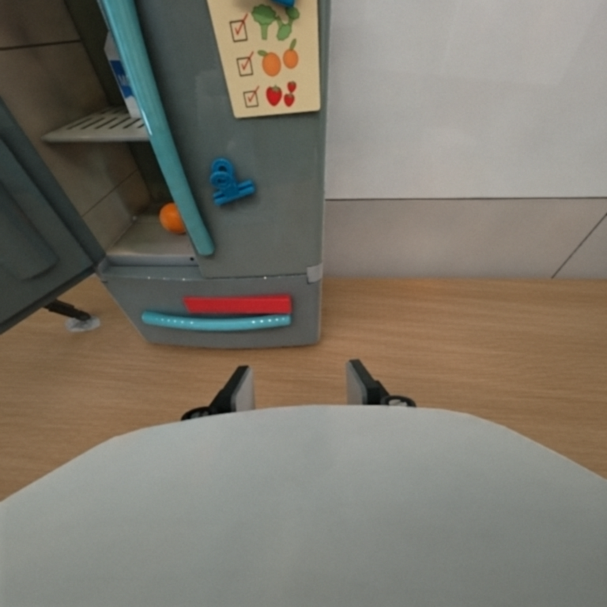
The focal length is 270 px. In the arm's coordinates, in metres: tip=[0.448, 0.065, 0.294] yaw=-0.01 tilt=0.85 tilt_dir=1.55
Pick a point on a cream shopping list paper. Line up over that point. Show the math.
Cream shopping list paper: at (281, 70)
Where the gripper would land: (307, 495)
Error right in the image ≈ -0.002 m
Error up in the image ≈ 0.250 m
Image right, in the arm's axes = (cos(yaw), sin(yaw)) = (cos(-0.01), sin(-0.01)) = (1.000, -0.010)
Image up, in the arm's axes = (-sin(yaw), cos(yaw)) = (0.010, 1.000)
Move = error right × image right + error up × image up = -0.002 × (1.000, -0.010) + 0.250 × (0.010, 1.000) = (0.001, 0.250) m
Target = tip + move = (0.448, 0.065) + (0.001, 0.250) = (0.449, 0.315) m
Length of the move = √(0.001² + 0.250²) = 0.250 m
Lined up already (within 0.02 m)? 0.250 ≥ 0.02, so no
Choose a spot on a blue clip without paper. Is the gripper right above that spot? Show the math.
Blue clip without paper: at (231, 182)
Where the gripper would land: (307, 495)
Error right in the image ≈ -0.064 m
Error up in the image ≈ 0.232 m
Image right, in the arm's axes = (cos(yaw), sin(yaw)) = (cos(-0.01), sin(-0.01)) = (1.000, -0.010)
Image up, in the arm's axes = (-sin(yaw), cos(yaw)) = (0.010, 1.000)
Move = error right × image right + error up × image up = -0.064 × (1.000, -0.010) + 0.232 × (0.010, 1.000) = (-0.062, 0.233) m
Target = tip + move = (0.448, 0.065) + (-0.062, 0.233) = (0.386, 0.298) m
Length of the move = √((-0.062)² + 0.233²) = 0.241 m
Lined up (within 0.02 m)? 0.241 ≥ 0.02, so no
